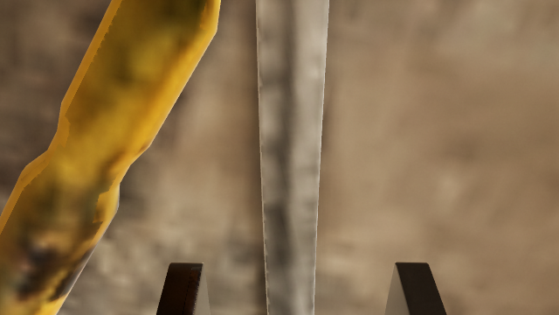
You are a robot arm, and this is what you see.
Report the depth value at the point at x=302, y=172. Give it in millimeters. 106mm
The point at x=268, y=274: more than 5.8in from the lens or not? nope
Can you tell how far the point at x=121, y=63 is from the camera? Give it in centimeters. 8.4cm
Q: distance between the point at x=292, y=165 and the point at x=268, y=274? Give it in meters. 0.030m
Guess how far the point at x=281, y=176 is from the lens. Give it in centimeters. 10.6cm
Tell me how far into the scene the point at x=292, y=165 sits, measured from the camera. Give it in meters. 0.105m
